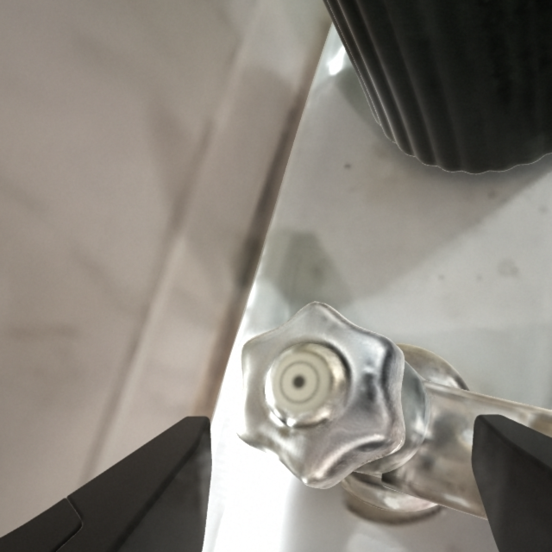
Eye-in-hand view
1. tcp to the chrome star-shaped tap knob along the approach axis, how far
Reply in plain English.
5 millimetres in the pointing direction.
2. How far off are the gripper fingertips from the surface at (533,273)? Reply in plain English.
That's about 95 millimetres.
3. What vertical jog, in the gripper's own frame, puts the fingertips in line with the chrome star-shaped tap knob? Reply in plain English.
Around 3 millimetres up, I think.
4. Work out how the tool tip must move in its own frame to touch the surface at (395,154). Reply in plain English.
Using the gripper's own axes, the move from the fingertips to the surface at (395,154) is 27 millimetres to the right, 43 millimetres up and 111 millimetres forward.
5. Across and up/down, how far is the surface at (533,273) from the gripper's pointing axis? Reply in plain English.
Aligning the claw with the surface at (533,273) in the end effector's frame takes 61 millimetres to the right and 13 millimetres up.
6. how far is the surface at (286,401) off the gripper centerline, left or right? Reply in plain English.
9 millimetres to the left.
